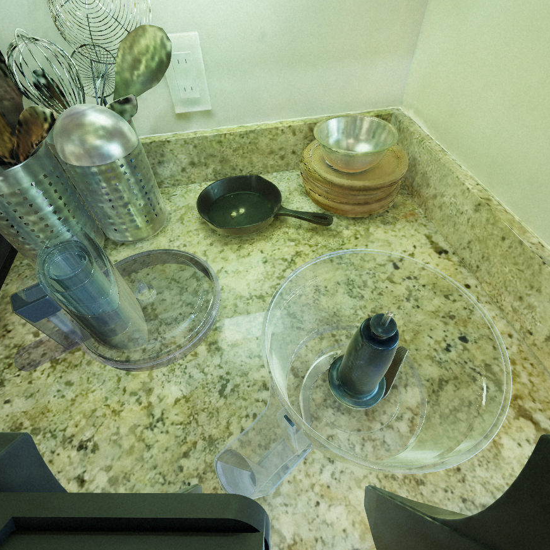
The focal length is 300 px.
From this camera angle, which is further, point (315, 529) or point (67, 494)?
point (315, 529)

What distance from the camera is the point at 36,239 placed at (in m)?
0.44

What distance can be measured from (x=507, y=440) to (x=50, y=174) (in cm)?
65.6

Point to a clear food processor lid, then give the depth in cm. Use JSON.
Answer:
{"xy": [160, 281], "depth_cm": 43.8}

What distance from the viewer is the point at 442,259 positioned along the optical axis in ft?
1.64

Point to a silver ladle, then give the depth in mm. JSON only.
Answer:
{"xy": [90, 126], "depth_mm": 324}

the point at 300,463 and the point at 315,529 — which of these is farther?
the point at 300,463

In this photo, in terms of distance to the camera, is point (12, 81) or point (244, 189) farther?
point (244, 189)

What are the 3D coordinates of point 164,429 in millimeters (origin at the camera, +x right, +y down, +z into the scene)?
(-127, 179, 349)

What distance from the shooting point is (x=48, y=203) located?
16.75 inches

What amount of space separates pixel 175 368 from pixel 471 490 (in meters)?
0.36

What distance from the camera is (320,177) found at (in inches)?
20.71

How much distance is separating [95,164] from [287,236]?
1.013ft

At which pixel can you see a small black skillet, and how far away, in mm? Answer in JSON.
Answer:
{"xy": [222, 199], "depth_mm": 613}

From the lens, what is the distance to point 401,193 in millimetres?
615

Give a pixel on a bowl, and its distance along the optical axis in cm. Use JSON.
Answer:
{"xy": [346, 133], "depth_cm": 56.8}

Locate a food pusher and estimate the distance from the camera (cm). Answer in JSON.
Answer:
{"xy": [92, 282], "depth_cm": 31.1}

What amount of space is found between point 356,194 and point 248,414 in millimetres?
384

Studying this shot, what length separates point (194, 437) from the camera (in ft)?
1.12

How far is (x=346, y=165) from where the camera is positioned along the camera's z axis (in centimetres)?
50.5

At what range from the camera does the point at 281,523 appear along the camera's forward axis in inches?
11.48

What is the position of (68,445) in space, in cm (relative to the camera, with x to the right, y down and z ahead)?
(-23.3, 19.2, 34.2)
